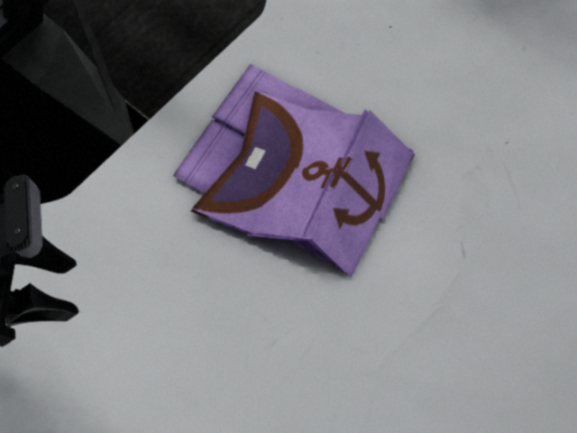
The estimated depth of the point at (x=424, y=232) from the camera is 2.3 m.
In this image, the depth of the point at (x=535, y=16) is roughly 2.5 m.
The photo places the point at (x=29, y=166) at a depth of 2.9 m.
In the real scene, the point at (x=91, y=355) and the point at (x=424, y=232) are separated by 0.4 m, point to point.
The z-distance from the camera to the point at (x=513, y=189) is 2.4 m.
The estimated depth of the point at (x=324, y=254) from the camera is 2.3 m.
